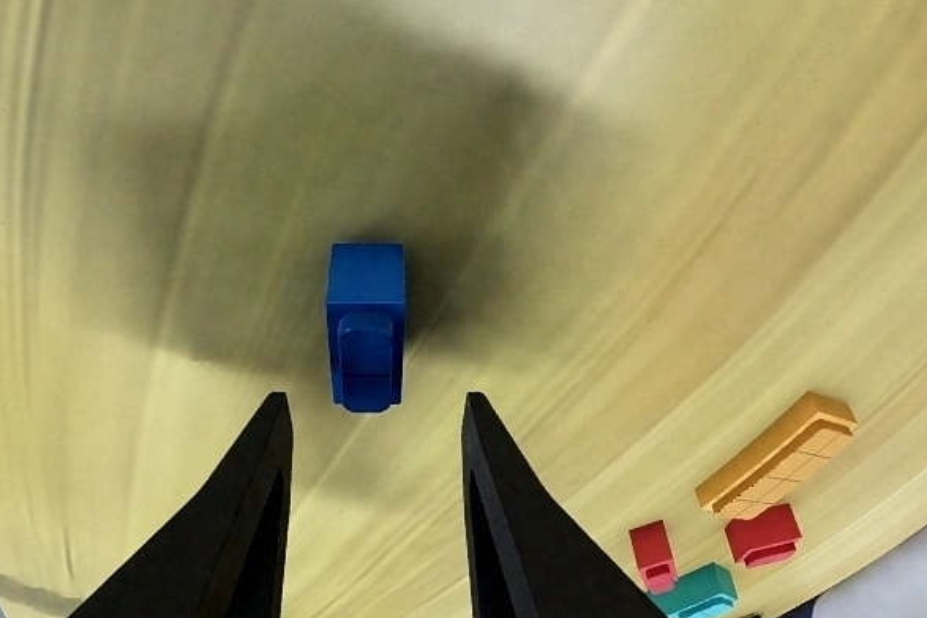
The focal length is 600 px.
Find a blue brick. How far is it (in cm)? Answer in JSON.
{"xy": [376, 346], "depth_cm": 11.6}
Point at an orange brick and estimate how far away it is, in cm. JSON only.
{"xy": [728, 489], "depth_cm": 19.1}
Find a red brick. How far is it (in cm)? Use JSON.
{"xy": [653, 536], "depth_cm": 22.1}
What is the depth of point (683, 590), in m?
0.271
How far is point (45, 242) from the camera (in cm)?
12.6
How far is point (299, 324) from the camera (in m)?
0.144
